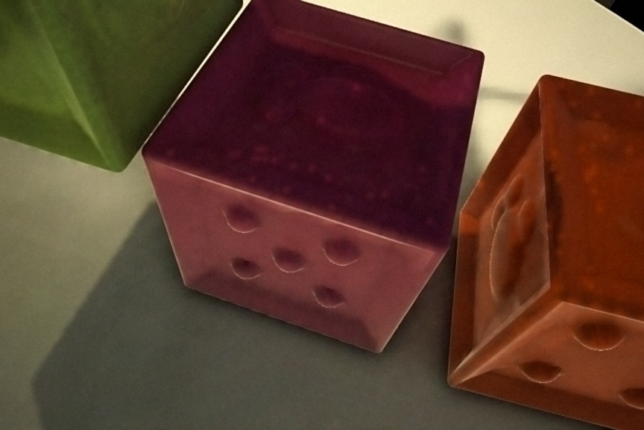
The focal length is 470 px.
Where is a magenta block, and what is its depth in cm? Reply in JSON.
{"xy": [357, 144], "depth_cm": 8.8}
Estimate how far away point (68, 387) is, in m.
0.11
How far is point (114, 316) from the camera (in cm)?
11.7
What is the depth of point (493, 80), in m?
0.18
